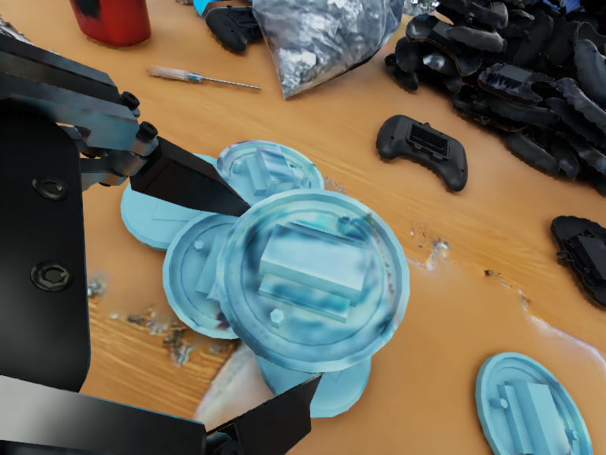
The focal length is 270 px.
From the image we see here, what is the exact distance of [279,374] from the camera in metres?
0.153

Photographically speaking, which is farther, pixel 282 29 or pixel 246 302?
pixel 282 29

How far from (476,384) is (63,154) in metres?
0.272

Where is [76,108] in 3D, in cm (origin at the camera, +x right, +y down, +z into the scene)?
(-5.4, -2.8, 6.5)

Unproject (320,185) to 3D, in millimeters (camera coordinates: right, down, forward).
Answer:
(15, -36, 234)

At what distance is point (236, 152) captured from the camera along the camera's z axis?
238 millimetres

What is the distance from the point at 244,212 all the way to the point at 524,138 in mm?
465

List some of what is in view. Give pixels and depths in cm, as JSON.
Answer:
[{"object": "black controller back shell", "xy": [413, 136], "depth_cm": 35.2}]

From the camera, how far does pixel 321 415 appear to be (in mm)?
156

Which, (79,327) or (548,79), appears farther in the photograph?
(548,79)

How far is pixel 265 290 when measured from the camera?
4.78 inches

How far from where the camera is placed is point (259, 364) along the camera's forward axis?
0.156 meters

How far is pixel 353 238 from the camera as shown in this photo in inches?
5.68

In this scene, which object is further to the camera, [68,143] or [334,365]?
[334,365]

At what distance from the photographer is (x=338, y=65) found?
353 millimetres

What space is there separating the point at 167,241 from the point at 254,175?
0.264ft

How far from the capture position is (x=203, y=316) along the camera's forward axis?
0.179 metres

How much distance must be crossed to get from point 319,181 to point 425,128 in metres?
0.206
